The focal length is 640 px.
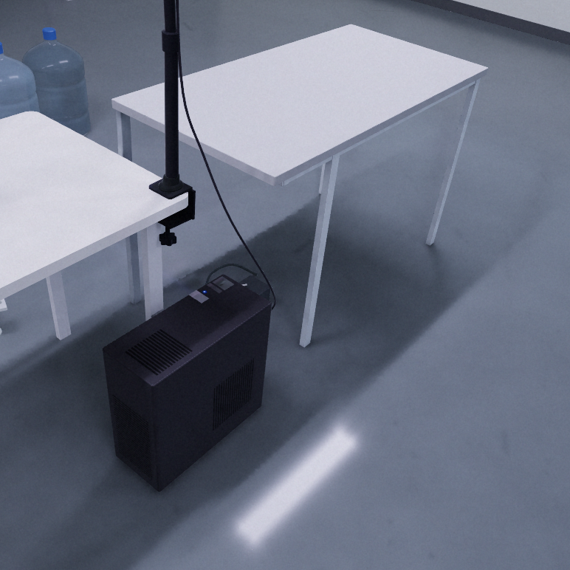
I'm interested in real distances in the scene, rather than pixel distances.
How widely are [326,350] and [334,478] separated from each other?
51.8 cm

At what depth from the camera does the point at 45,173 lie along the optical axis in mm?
1459

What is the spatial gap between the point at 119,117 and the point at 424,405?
126.7 centimetres

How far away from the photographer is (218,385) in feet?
5.44

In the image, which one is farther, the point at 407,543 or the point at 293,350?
the point at 293,350

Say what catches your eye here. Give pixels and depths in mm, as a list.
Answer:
- computer [217,365]: 1604 mm
- side table [324,104]: 1921 mm

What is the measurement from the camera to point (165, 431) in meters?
1.55

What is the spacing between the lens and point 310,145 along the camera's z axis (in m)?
1.70

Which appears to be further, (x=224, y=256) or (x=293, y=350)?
(x=224, y=256)

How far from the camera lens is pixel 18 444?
1762 mm

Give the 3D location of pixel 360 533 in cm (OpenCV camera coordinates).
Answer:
(19.6, 64.4, 164.2)

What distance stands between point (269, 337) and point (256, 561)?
0.82 meters

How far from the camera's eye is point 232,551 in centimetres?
157.1

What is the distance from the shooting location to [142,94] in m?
1.86

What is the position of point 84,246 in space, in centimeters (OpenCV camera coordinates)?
(-39.1, -7.4, 125.2)

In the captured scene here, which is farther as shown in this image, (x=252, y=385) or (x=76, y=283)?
(x=76, y=283)

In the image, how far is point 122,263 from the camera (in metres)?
2.46

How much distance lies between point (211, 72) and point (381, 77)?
0.56 meters
